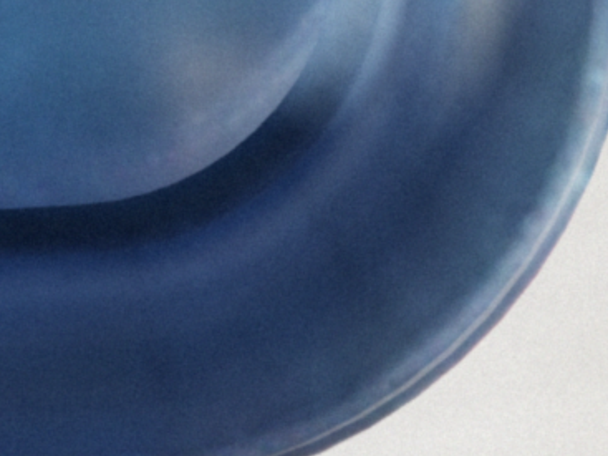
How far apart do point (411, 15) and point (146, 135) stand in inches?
1.61

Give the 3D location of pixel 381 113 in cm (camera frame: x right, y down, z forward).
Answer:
(1.0, -1.5, 15.9)

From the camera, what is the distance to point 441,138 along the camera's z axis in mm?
143

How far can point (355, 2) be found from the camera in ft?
0.56

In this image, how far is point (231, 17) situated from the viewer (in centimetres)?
16.9

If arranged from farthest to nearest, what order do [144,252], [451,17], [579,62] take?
[144,252], [451,17], [579,62]

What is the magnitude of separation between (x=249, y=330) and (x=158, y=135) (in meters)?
0.04

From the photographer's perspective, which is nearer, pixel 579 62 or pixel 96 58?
pixel 579 62

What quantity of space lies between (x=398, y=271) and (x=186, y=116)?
0.162 feet

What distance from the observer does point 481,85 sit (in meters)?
0.14

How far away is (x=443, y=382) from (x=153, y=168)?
0.194 feet

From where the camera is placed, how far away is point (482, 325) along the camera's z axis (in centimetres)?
12.4

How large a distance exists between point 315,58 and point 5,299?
5.5 cm

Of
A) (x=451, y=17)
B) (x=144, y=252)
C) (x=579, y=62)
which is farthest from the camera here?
(x=144, y=252)

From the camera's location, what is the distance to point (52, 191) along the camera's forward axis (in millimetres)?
171

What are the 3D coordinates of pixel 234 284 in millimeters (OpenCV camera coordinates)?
(-9, 7, 153)

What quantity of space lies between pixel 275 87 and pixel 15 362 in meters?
0.06

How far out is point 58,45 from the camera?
0.541 ft

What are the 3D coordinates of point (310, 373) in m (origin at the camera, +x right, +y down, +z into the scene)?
(0.001, 0.015, 0.130)

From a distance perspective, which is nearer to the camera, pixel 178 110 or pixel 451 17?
pixel 451 17

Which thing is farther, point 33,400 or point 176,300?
point 176,300

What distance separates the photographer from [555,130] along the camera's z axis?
122 millimetres

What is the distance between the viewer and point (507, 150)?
0.13 metres
